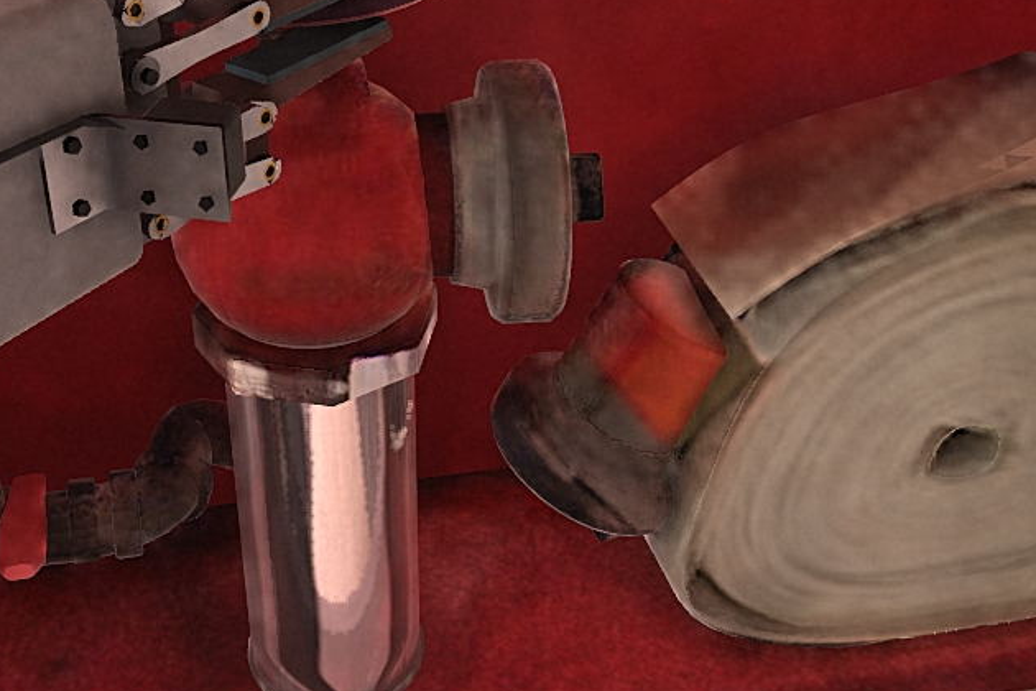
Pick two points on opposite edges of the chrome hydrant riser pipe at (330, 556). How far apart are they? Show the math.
Actual size: about 7.9 cm
Endpoints: (243, 562), (417, 551)
Apparent size = sqrt((417 - 243)^2 + (562 - 551)^2) = 174 px
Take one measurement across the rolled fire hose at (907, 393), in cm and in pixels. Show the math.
Actual size: about 26.6 cm
Endpoints: (822, 112), (978, 626)
Apparent size = sqrt((978 - 822)^2 + (626 - 112)^2) = 537 px
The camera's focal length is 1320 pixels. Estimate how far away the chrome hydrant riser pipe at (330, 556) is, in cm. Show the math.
Distance = focal length * actual size / apparent size = 1320 * 7.9 / 174 = 59.9 cm
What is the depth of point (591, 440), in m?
0.589
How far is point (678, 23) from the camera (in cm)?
65.0
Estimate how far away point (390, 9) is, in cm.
44.5
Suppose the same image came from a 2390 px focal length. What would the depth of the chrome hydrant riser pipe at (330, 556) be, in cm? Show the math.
Distance = focal length * actual size / apparent size = 2390 * 7.9 / 174 = 108.5 cm
